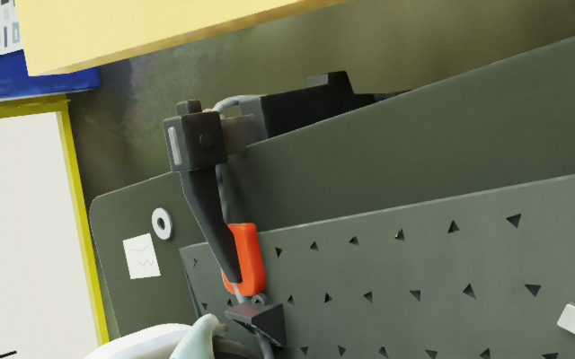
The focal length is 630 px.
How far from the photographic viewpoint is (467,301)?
0.242 m

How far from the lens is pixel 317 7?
360mm

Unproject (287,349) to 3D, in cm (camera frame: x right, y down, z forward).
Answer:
(0.0, 8.9, 32.8)

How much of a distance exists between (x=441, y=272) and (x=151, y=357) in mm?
123

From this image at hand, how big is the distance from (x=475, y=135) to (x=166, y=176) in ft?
0.695

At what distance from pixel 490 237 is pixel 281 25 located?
5.015ft

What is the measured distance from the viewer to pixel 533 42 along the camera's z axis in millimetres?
1225

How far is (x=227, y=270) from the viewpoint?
321 millimetres

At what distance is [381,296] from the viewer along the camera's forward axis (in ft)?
0.893

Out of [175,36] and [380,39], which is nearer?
[175,36]

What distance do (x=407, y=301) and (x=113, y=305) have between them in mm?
281

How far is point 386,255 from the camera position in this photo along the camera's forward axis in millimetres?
266

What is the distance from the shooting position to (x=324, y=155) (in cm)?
29.4

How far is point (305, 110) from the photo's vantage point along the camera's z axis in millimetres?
357

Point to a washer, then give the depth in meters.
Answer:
(155,225), 0.404 meters

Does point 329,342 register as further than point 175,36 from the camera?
No

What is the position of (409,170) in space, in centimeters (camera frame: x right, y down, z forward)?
(5.1, -0.4, 26.2)

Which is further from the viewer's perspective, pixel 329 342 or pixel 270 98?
pixel 270 98
